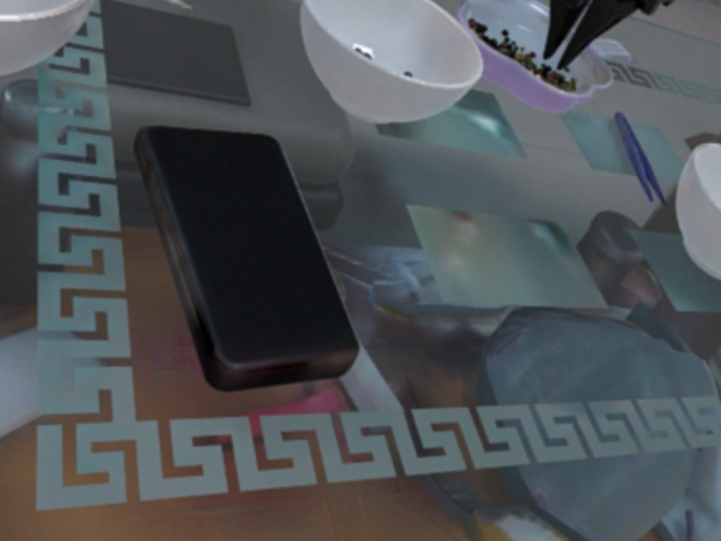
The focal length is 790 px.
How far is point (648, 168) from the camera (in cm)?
63.0
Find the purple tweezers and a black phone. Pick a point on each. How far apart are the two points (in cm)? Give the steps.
Purple tweezers: pixel (623, 124), depth ≈ 66.2 cm
Black phone: pixel (224, 212), depth ≈ 37.5 cm
Offset across the image ≈ 26.5 cm
Depth offset = 66.2 − 37.5 = 28.7 cm
Distance = √(offset across the image² + depth offset²) = √(26.5² + 28.7²) = 39.1 cm
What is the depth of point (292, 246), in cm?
38.0
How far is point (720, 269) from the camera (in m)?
0.547
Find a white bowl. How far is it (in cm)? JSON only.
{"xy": [397, 13], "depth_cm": 53.9}
